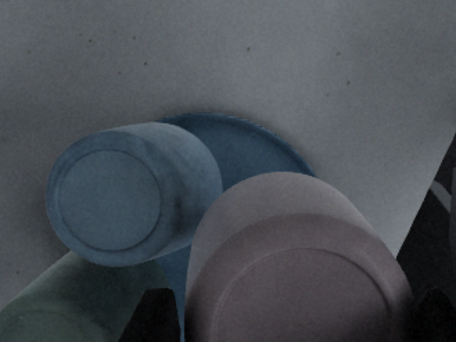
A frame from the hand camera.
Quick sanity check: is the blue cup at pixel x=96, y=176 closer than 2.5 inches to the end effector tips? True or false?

False

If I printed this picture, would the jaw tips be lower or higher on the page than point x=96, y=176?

Lower

